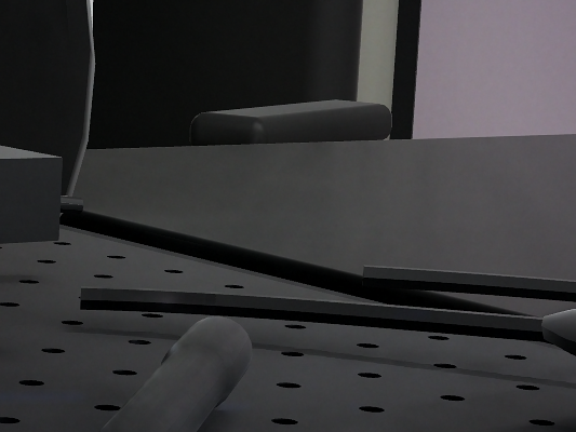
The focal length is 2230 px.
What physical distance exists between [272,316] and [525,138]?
76.1 centimetres

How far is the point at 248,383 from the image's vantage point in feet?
1.901

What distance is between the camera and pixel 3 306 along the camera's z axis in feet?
2.173

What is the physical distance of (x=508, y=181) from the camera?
1138 millimetres

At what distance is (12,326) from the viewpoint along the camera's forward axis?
2.072 feet

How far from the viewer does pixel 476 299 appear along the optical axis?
780 millimetres

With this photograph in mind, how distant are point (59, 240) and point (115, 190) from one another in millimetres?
199

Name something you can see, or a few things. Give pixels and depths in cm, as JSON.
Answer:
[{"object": "dark grey cylinder", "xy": [170, 402], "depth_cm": 46.1}]

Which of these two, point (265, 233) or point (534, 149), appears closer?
point (265, 233)

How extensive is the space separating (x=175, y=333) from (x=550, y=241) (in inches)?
12.94

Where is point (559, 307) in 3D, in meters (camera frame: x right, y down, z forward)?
(0.095, 0.032, 0.777)

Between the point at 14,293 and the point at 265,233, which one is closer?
the point at 14,293

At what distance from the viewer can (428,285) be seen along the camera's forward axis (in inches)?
27.00

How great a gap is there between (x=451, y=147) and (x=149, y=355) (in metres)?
0.699

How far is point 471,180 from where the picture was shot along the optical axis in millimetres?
1131

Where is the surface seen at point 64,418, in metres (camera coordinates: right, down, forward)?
(-0.053, 0.048, 0.524)

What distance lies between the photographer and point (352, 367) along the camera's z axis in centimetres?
61.1

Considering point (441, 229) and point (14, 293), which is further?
point (441, 229)
